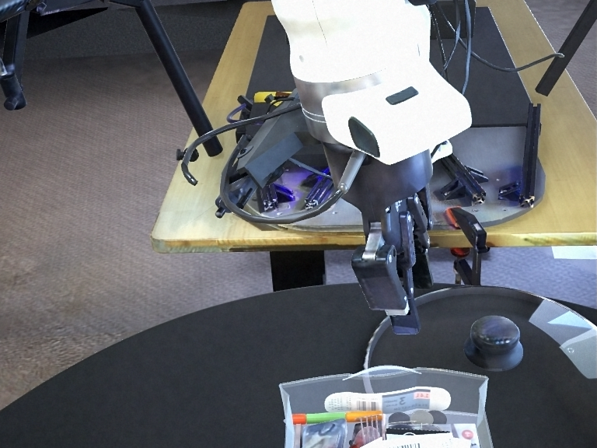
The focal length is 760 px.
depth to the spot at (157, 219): 1142 millimetres
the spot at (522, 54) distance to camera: 1580 millimetres
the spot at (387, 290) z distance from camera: 547 millimetres
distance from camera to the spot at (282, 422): 766 millimetres
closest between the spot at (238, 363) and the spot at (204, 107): the spot at (238, 363)
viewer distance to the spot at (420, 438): 570 millimetres
